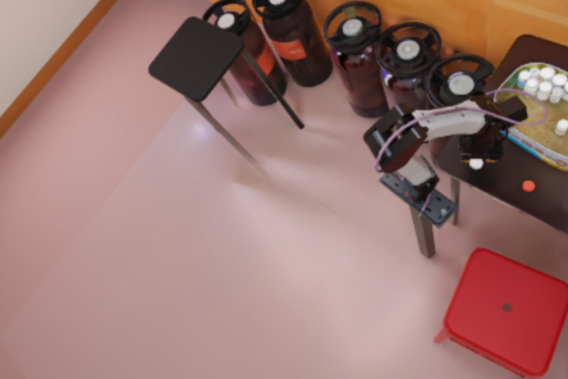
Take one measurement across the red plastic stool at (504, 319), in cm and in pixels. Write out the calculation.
True size ≈ 30.1 cm
Edge pixels: (488, 359), (527, 266)
Apparent size = √((527 − 488)² + (359 − 266)²) = 101 px
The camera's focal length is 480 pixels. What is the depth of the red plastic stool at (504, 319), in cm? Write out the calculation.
Distance = focal length × true size / apparent size = 480 × 30.1 / 101 = 143.0 cm
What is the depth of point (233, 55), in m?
1.828
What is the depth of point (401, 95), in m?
1.837
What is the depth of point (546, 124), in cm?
130.8
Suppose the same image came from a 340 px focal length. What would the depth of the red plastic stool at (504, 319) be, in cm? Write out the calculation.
Distance = focal length × true size / apparent size = 340 × 30.1 / 101 = 101.3 cm
